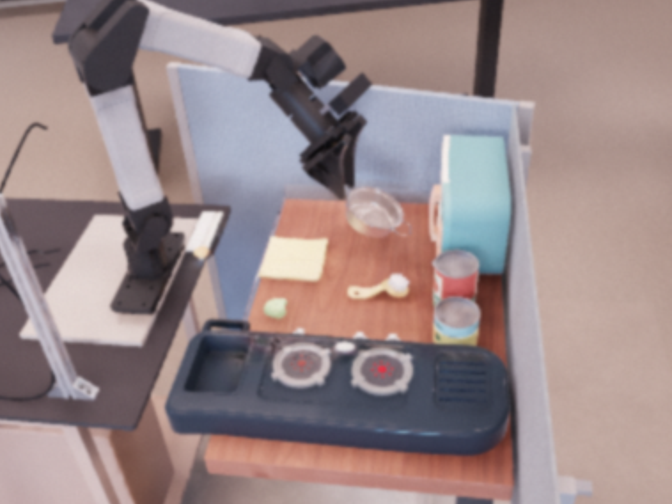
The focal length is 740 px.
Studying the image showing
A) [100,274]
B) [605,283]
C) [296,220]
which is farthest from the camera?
[605,283]

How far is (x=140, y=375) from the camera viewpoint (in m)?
1.080

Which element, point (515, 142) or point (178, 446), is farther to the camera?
point (178, 446)

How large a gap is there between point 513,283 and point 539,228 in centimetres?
143.9

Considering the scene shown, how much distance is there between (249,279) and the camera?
1739 millimetres

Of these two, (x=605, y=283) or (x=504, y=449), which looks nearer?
(x=504, y=449)

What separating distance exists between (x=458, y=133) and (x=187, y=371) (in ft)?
2.097

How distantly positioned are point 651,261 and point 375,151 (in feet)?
4.276

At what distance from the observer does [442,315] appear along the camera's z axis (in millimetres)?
1072

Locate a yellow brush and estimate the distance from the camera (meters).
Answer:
(398, 281), 1.164 meters

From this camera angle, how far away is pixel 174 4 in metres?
2.219

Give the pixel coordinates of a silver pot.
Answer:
[360,206]

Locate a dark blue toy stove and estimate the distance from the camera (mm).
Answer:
(220,377), 1043 mm

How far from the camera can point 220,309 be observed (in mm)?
1842

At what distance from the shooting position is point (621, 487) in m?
1.699

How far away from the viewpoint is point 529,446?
0.846m

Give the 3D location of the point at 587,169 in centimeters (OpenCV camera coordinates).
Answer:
(91.9, -30.0, 272.8)

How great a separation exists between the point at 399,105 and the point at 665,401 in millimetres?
1119

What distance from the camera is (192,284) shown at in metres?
1.235

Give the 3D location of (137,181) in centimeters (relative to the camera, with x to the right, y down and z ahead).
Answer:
(-29.8, -10.5, 109.9)

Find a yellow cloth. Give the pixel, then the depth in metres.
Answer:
(307, 258), 1.251 metres
